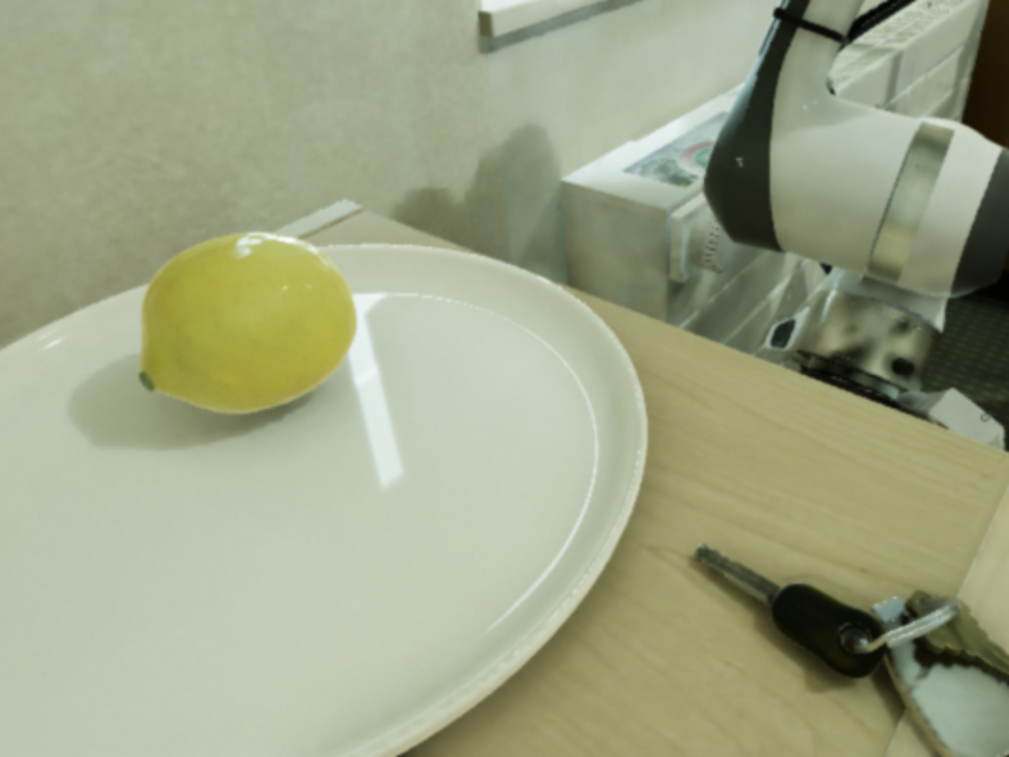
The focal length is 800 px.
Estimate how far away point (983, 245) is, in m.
0.432
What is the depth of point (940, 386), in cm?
147.6
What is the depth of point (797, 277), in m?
1.073
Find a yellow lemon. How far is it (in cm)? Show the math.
Position in the image: (279, 328)
Opposite edges: (246, 412), (252, 232)
Span in the image = √((252 - 246)² + (412 - 232)²) = 180 px
Real span ≈ 6.5 cm
Depth = focal length · real span / span in the image = 800 · 6.5 / 180 = 28.9 cm
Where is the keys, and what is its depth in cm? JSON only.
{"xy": [955, 707], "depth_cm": 20.3}
